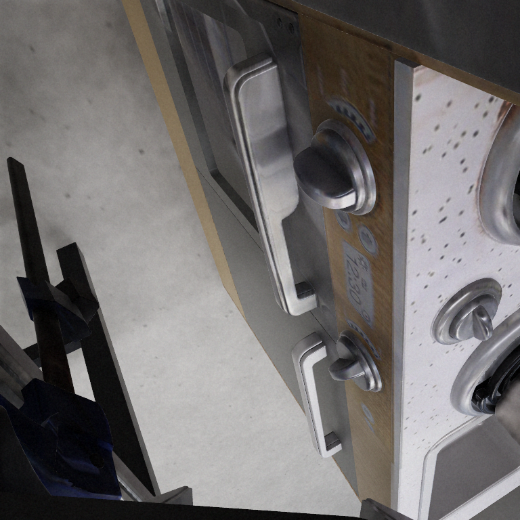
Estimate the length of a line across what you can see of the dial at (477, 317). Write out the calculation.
Real size ≈ 2.0 cm
Endpoints: (457, 313), (492, 320)
Size in the image = √((492 - 457)² + (320 - 313)²) = 36 px
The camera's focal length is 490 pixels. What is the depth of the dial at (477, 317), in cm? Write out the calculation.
Distance from the camera = focal length · real size / size in the image = 490 · 2.0 / 36 = 27.2 cm
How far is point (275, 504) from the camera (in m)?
1.860
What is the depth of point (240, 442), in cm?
147.6
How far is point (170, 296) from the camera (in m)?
1.012
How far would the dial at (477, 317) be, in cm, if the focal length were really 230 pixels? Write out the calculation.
Distance from the camera = focal length · real size / size in the image = 230 · 2.0 / 36 = 12.8 cm
